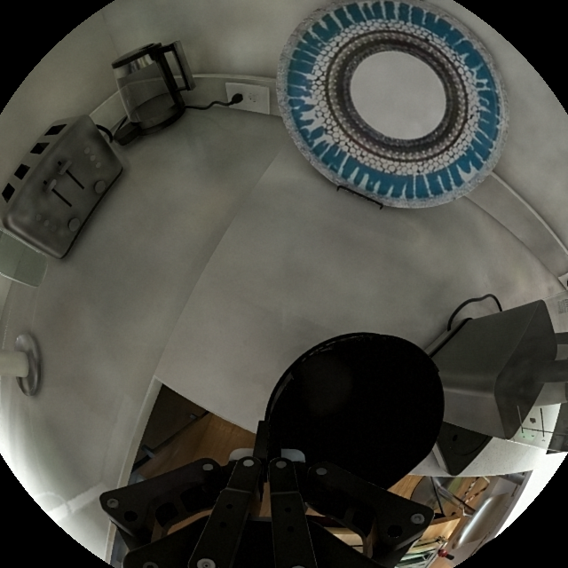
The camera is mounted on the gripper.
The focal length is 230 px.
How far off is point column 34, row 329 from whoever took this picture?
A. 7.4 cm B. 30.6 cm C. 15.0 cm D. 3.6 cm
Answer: B. 30.6 cm
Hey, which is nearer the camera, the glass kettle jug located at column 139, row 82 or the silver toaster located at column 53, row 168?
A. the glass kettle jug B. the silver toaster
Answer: B. the silver toaster
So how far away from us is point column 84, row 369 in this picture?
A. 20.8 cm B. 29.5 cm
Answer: B. 29.5 cm
